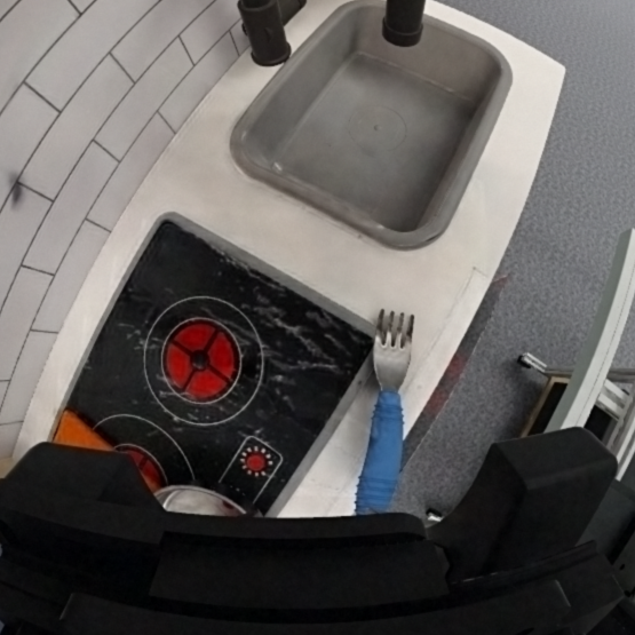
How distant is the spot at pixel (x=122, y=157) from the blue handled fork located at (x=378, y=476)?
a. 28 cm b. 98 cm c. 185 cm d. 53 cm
a. 28 cm
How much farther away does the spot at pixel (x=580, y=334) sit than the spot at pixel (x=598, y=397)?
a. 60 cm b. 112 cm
a. 60 cm
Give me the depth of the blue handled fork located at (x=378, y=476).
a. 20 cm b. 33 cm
a. 20 cm
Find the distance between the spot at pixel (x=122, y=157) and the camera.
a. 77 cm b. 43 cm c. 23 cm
c. 23 cm
